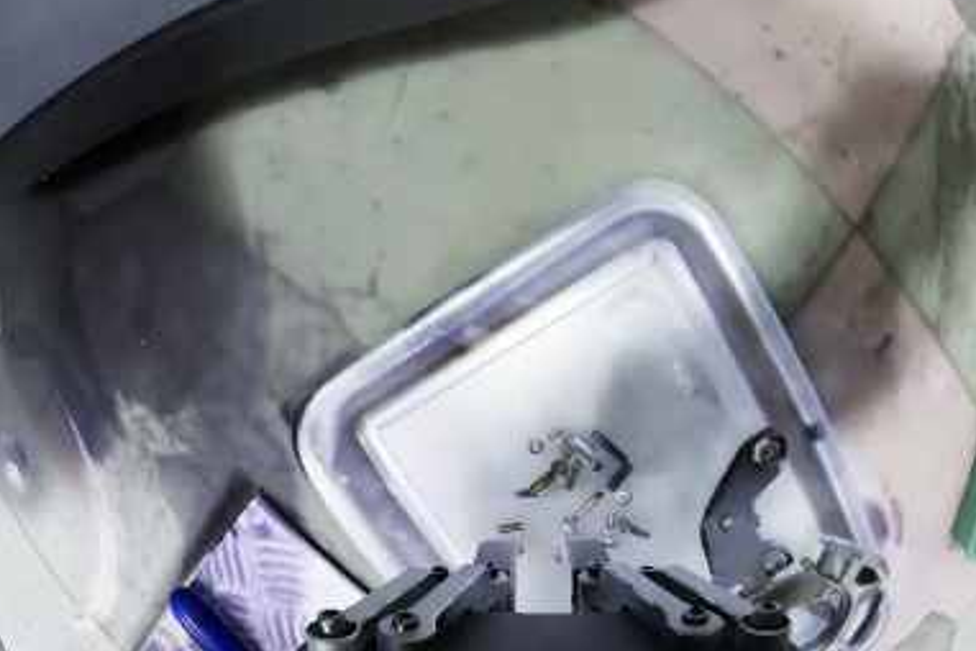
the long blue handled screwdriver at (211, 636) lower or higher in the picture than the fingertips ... lower
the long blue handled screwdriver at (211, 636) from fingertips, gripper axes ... 18cm to the left, then 9cm down, then 2cm forward
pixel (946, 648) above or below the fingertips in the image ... below
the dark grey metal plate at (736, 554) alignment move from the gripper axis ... 10cm to the right, then 3cm down
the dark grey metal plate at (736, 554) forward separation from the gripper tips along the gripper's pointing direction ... 3cm
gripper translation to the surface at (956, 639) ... 33cm to the right, then 16cm down, then 6cm forward
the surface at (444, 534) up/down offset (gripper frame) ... 1cm down
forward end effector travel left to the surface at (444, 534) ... 3cm
